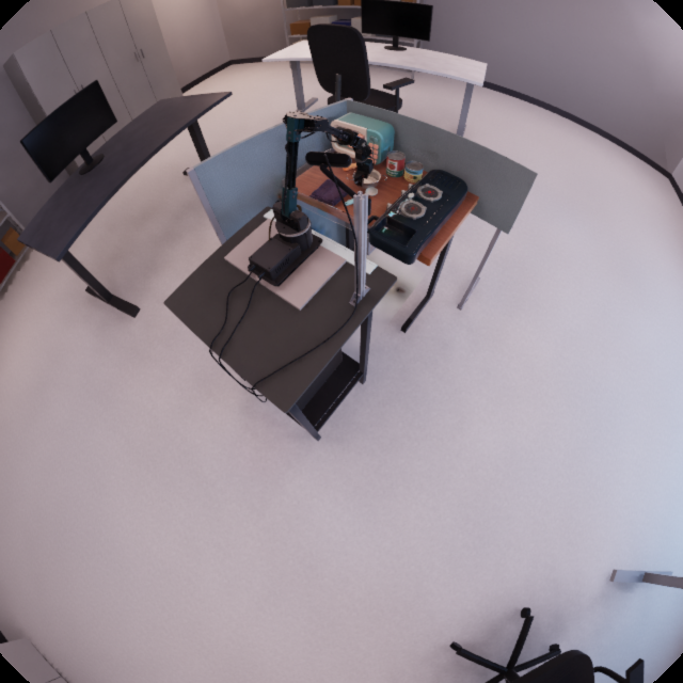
**Could you estimate how far the black toy stove near column 402, row 217 is from the camera (m)? Roughly is fine. Return JSON.**
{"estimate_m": 0.9}

**For this photo, is the surface at column 244, row 434 or the surface at column 113, row 288 closer to the camera? Return JSON.**
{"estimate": "surface at column 244, row 434"}

**Distance of the black toy stove near column 402, row 217 relative to the surface at column 447, row 641 (m)? Roughly is fine. Return JSON.**
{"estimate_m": 1.8}

**Along the camera's optical axis, how much farther is the surface at column 329, row 47 than the surface at column 447, row 641 (m)? Roughly is fine. Return JSON.**
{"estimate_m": 0.4}

**camera to the surface at column 596, row 453 distance pls
(Unit: m) Roughly is fine. Return JSON.**
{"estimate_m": 1.2}

